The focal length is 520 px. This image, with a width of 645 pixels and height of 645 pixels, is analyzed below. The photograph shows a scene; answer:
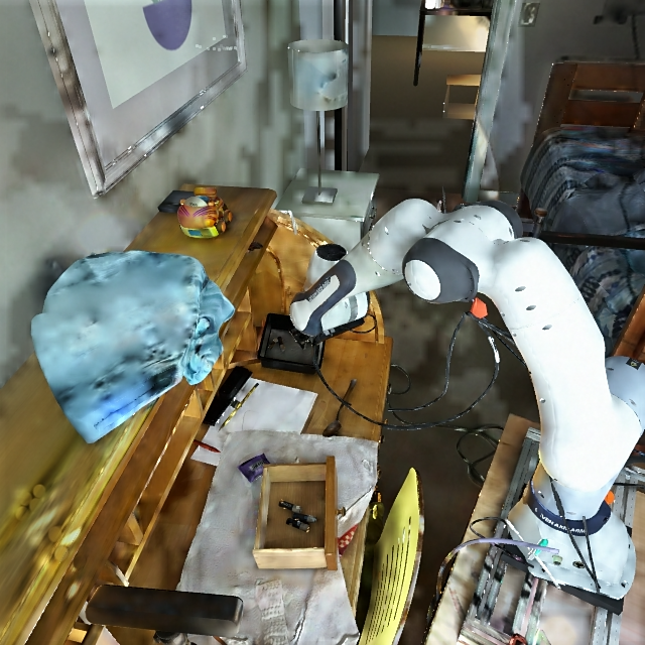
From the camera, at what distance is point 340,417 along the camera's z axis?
1278mm

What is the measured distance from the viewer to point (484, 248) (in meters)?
0.751

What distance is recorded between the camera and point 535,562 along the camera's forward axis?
3.073ft

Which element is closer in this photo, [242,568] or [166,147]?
[242,568]

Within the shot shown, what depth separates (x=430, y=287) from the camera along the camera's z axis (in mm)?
752

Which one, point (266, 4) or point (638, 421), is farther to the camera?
point (266, 4)

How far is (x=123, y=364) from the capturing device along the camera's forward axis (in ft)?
2.456

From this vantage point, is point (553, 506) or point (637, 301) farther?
point (637, 301)

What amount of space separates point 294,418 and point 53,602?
2.367 ft

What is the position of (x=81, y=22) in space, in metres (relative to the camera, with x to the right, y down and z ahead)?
(-0.430, -0.535, 0.921)

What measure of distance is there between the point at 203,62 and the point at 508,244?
3.587ft

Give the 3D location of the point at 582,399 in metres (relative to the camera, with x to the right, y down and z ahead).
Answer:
(0.355, 0.105, 0.706)

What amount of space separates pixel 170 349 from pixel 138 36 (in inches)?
29.41

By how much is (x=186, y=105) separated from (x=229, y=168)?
1.327 ft

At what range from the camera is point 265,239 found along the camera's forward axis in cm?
122.9

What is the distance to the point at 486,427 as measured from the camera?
218.2cm

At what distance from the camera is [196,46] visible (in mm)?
1368
